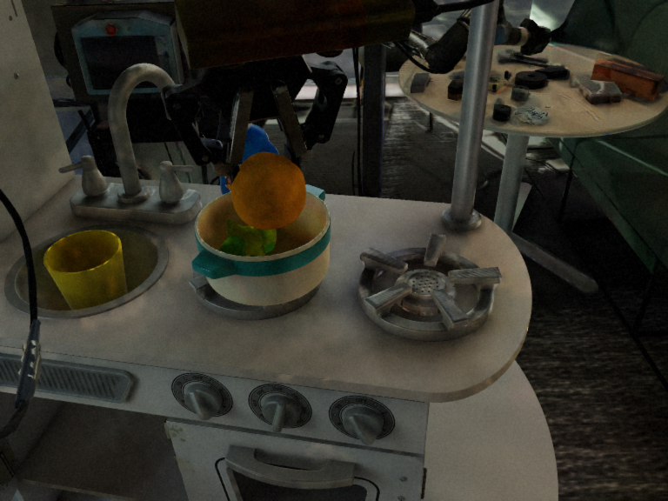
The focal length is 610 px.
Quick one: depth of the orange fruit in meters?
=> 0.47
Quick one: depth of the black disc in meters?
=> 2.21
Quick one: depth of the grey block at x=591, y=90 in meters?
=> 2.12
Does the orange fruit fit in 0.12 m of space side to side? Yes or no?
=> yes
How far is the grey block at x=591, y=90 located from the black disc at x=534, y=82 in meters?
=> 0.20
